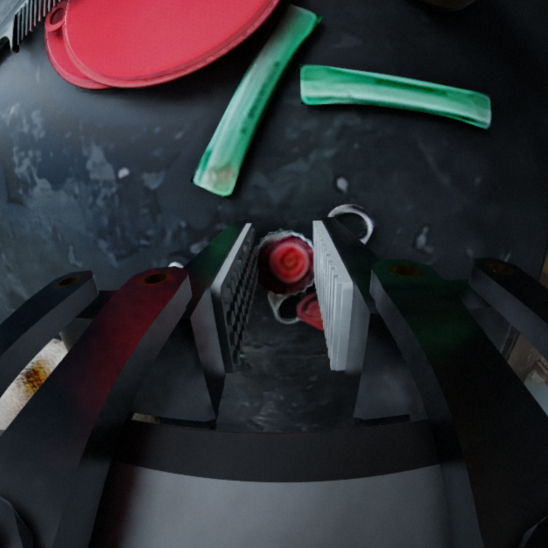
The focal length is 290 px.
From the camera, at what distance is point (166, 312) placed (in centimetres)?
3.6

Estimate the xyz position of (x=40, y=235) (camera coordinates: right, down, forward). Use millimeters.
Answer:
(-127, -21, 121)

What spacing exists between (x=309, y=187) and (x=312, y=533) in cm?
10.8

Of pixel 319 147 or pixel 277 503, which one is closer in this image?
pixel 277 503

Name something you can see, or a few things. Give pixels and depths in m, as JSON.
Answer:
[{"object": "green plastic tube", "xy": [312, 80], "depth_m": 0.088}, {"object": "crown cap", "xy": [286, 255], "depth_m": 0.108}]

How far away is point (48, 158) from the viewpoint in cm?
10.4

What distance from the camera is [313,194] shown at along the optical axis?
109 millimetres

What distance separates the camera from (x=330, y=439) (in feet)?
0.071

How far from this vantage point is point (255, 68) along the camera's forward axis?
0.278 feet

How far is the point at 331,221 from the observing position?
0.306 ft

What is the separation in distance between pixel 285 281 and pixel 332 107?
0.230 ft

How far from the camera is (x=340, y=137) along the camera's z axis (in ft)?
0.327

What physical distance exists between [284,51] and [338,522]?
0.117 m

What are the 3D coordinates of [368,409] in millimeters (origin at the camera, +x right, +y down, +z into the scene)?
(17, 25, 47)

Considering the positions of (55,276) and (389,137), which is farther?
(55,276)

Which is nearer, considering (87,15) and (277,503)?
(277,503)

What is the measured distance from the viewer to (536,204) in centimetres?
10.2

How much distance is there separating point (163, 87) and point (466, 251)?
0.150 meters
